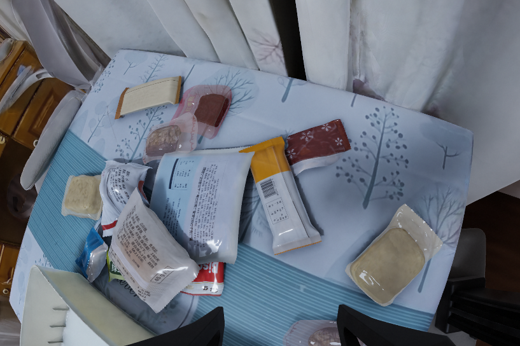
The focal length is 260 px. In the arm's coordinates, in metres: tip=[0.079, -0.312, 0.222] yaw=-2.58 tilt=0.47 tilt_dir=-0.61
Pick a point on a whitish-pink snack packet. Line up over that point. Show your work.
Whitish-pink snack packet: pixel (168, 272)
Spot straight below the gripper: (301, 284)
Gap right in the image ≈ -0.126 m
Gap up in the image ≈ 0.011 m
Image right, in the arm's axes = (cos(yaw), sin(yaw)) = (cos(-2.58), sin(-2.58)) = (-0.846, -0.533)
Image up, in the arm's axes = (-sin(yaw), cos(yaw)) = (0.533, -0.846)
Move = gap right × image right + gap up × image up = -0.126 × (-0.846, -0.533) + 0.011 × (0.533, -0.846) = (0.112, 0.058) m
New position = tip + move = (0.079, -0.312) + (0.112, 0.058) = (0.191, -0.254) m
Distance to move = √(0.112² + 0.058²) = 0.126 m
Lined up before the move (within 0.02 m)? 0.126 ≥ 0.02, so no
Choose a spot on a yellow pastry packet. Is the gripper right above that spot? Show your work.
Yellow pastry packet: pixel (391, 257)
Spot straight below the gripper: (301, 284)
Gap right in the image ≈ 0.093 m
Gap up in the image ≈ 0.024 m
Image right, in the arm's axes = (cos(yaw), sin(yaw)) = (cos(-2.58), sin(-2.58)) = (-0.846, -0.533)
Image up, in the arm's axes = (-sin(yaw), cos(yaw)) = (0.533, -0.846)
Move = gap right × image right + gap up × image up = 0.093 × (-0.846, -0.533) + 0.024 × (0.533, -0.846) = (-0.066, -0.070) m
New position = tip + move = (0.079, -0.312) + (-0.066, -0.070) = (0.013, -0.382) m
Distance to move = √((-0.066)² + (-0.070)²) = 0.096 m
Lined up (within 0.02 m)? 0.096 ≥ 0.02, so no
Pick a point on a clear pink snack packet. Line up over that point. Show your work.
Clear pink snack packet: pixel (207, 107)
Spot straight below the gripper: (301, 284)
Gap right in the image ≈ -0.119 m
Gap up in the image ≈ 0.224 m
Image right, in the arm's axes = (cos(yaw), sin(yaw)) = (cos(-2.58), sin(-2.58)) = (-0.846, -0.533)
Image up, in the arm's axes = (-sin(yaw), cos(yaw)) = (0.533, -0.846)
Move = gap right × image right + gap up × image up = -0.119 × (-0.846, -0.533) + 0.224 × (0.533, -0.846) = (0.220, -0.126) m
New position = tip + move = (0.079, -0.312) + (0.220, -0.126) = (0.299, -0.438) m
Distance to move = √(0.220² + (-0.126)²) = 0.254 m
Lined up before the move (within 0.02 m)? 0.254 ≥ 0.02, so no
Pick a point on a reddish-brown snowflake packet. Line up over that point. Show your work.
Reddish-brown snowflake packet: pixel (314, 154)
Spot straight below the gripper: (301, 284)
Gap right in the image ≈ 0.019 m
Gap up in the image ≈ 0.149 m
Image right, in the arm's axes = (cos(yaw), sin(yaw)) = (cos(-2.58), sin(-2.58)) = (-0.846, -0.533)
Image up, in the arm's axes = (-sin(yaw), cos(yaw)) = (0.533, -0.846)
Move = gap right × image right + gap up × image up = 0.019 × (-0.846, -0.533) + 0.149 × (0.533, -0.846) = (0.063, -0.136) m
New position = tip + move = (0.079, -0.312) + (0.063, -0.136) = (0.142, -0.448) m
Distance to move = √(0.063² + (-0.136)²) = 0.150 m
Lined up before the move (within 0.02 m)? 0.150 ≥ 0.02, so no
